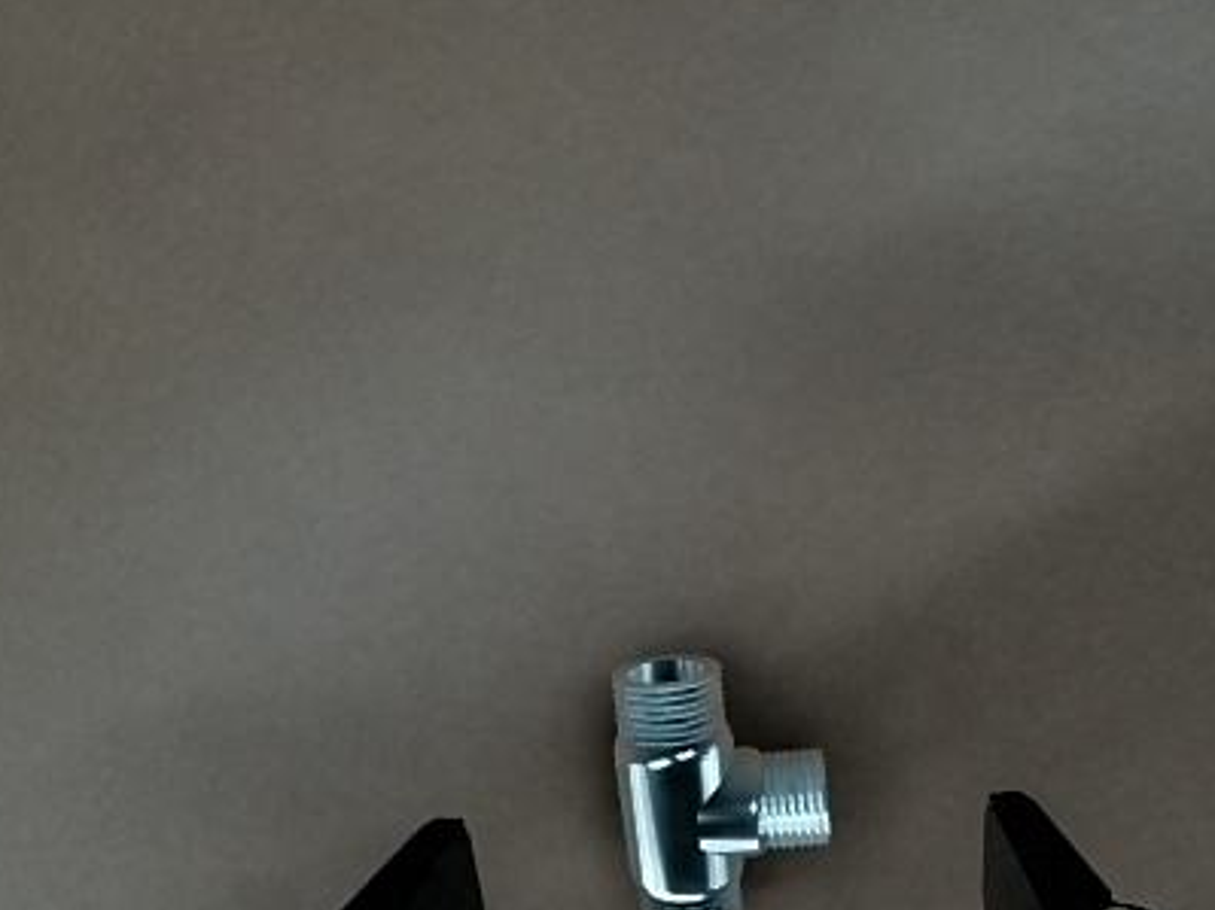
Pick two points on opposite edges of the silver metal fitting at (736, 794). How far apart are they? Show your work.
Real size ≈ 3.8 cm
Endpoints: (621, 811), (825, 782)
Size in the image = √((825 - 621)² + (811 - 782)²) = 206 px
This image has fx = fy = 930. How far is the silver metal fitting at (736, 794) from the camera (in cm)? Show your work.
Distance from the camera = focal length · real size / size in the image = 930 · 3.8 / 206 = 17.2 cm
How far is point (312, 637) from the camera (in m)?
0.186
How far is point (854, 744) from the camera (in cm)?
18.5
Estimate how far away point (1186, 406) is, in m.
0.170
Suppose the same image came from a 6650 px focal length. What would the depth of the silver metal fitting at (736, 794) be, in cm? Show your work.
Distance from the camera = focal length · real size / size in the image = 6650 · 3.8 / 206 = 122.7 cm
